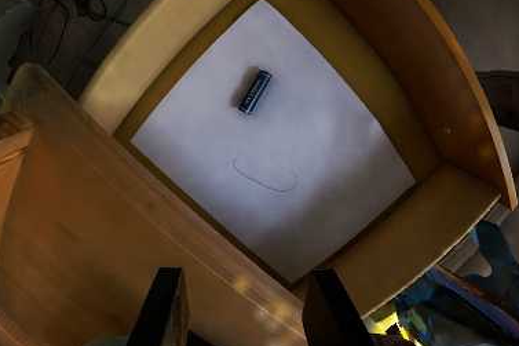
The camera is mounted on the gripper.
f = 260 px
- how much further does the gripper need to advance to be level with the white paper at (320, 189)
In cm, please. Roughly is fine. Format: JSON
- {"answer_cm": 22}
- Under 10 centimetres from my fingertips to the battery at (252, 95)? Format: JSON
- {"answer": false}
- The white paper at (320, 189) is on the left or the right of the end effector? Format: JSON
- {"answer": "right"}
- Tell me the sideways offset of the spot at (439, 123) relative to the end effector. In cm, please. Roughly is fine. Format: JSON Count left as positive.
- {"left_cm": -21}
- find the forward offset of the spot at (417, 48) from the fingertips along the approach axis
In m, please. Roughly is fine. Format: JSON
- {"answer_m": 0.13}
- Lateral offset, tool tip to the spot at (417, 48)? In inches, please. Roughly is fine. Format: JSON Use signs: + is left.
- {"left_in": -6}
